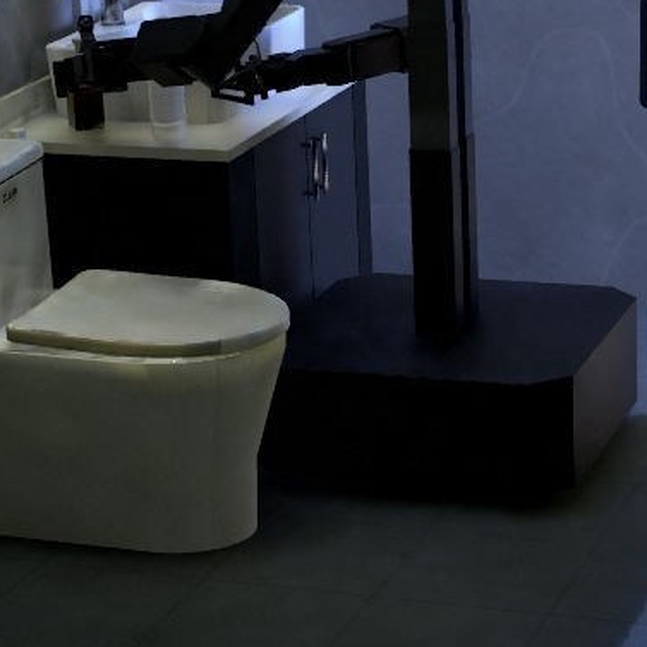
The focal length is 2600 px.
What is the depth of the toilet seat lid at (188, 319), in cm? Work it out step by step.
Real span ~ 44.9 cm
Endpoints: (36, 305), (286, 329)
Span in the image = sqrt((286 - 36)**2 + (329 - 305)**2) = 251 px
Depth = focal length * real span / span in the image = 2600 * 44.9 / 251 = 465.1 cm
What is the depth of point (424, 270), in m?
4.738
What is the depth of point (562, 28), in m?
5.625
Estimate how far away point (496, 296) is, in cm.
499.8
